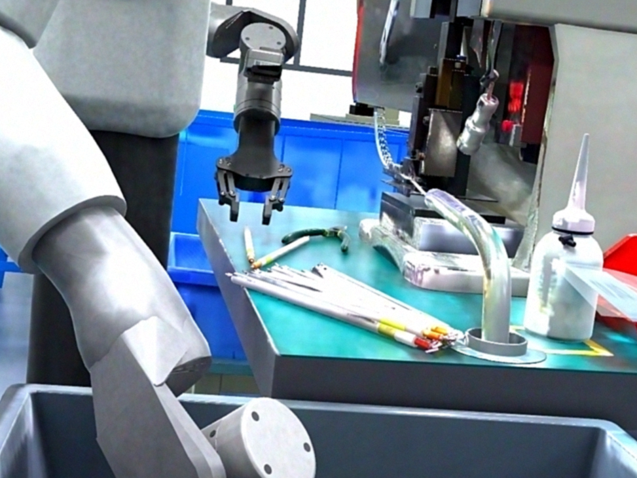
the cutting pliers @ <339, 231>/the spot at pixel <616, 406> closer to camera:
The spot at pixel <616, 406>
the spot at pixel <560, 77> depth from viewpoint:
37.3 inches
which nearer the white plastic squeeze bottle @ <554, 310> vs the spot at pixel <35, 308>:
The white plastic squeeze bottle @ <554, 310>
